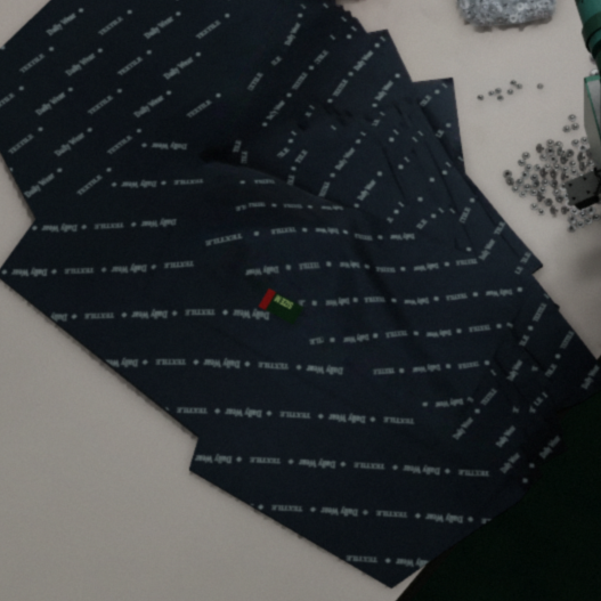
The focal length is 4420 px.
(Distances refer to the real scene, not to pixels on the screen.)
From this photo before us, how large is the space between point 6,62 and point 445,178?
478 millimetres

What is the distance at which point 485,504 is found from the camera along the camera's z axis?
4.289 metres

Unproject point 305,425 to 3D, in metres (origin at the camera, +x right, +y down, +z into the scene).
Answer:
(0.004, 0.123, 4.331)

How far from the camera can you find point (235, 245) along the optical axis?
4390mm

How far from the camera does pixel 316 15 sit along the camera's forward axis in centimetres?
457.8

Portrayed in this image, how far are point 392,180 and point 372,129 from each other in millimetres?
61

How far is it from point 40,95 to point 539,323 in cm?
57.9

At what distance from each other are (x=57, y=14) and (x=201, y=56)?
162 mm

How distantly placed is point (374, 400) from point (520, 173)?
30.4cm

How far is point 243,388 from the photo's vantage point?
171.27 inches

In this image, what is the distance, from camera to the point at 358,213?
14.568 feet

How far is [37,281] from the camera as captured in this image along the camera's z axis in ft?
14.538

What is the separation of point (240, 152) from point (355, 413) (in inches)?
12.64

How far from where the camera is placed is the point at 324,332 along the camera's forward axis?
171.99 inches

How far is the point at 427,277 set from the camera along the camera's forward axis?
4406 millimetres

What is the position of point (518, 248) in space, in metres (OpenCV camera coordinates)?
(0.218, -0.053, 4.429)

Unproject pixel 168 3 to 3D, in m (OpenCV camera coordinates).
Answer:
(-0.138, -0.308, 4.594)

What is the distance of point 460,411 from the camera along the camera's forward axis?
4334mm
